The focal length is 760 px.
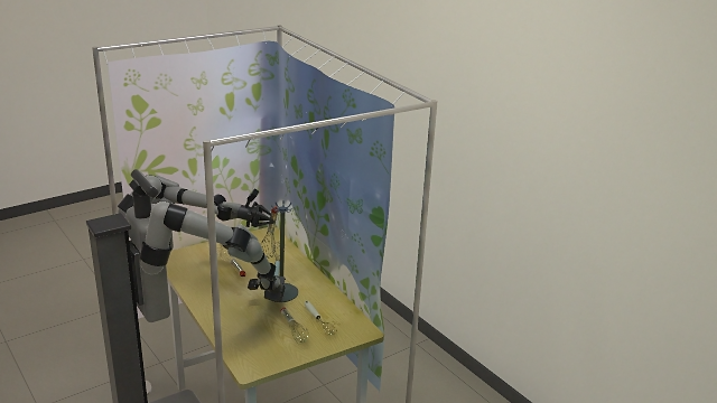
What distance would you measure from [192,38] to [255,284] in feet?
3.416

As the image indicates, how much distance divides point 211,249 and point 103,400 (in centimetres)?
173.8

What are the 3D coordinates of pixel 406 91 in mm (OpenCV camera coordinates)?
(163, -379, 2596)

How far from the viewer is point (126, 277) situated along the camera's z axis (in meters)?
2.692

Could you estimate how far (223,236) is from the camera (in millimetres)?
2586

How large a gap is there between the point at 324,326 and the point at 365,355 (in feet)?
0.692

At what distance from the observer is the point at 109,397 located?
11.837 ft

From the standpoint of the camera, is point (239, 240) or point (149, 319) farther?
point (149, 319)

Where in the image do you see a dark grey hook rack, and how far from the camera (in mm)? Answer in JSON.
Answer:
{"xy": [283, 211], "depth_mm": 2950}

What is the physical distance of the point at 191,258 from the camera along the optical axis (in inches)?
132.35

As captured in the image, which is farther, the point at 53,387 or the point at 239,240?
the point at 53,387

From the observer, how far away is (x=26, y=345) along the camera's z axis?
3937 millimetres

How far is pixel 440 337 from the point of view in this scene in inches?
158.42

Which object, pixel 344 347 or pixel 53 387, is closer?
pixel 344 347

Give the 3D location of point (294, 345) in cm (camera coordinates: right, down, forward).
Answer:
(-24.1, 53.9, 283.3)

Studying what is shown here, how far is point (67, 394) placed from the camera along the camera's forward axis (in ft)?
11.870

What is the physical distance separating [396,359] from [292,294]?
1.041 metres

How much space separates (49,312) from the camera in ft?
13.772
